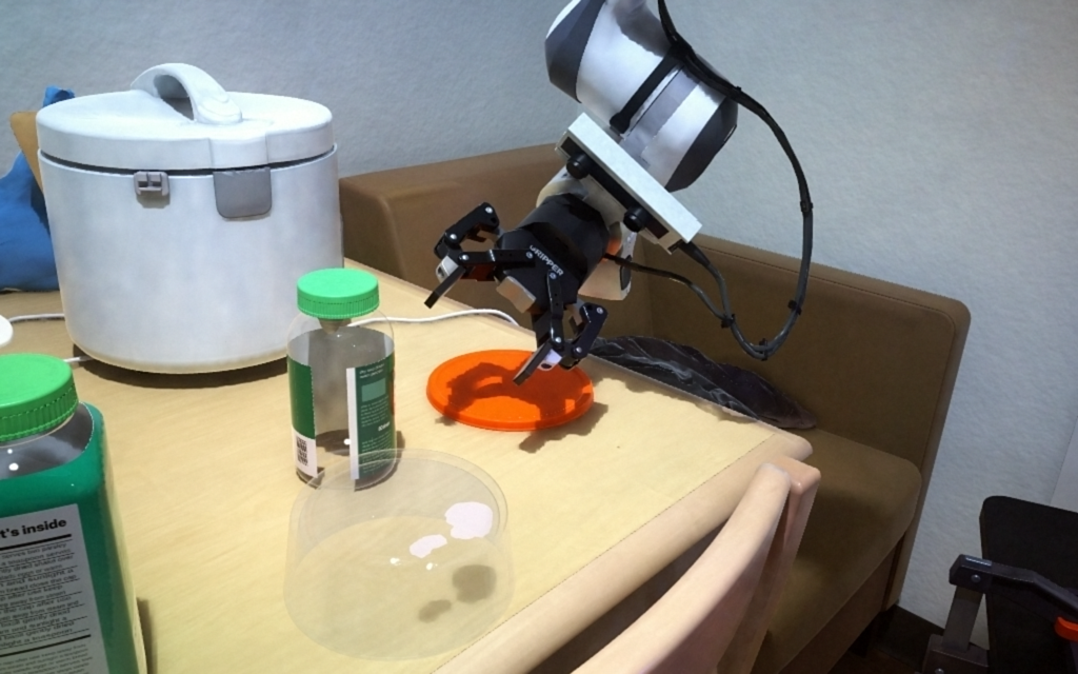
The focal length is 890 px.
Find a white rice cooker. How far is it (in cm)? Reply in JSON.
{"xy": [167, 258], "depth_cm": 76.4}
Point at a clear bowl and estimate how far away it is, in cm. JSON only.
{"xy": [419, 582], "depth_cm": 50.8}
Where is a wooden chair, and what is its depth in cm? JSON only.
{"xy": [739, 579], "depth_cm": 45.0}
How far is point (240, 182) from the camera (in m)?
0.758
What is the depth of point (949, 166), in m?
1.374
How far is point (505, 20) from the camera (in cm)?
162.6
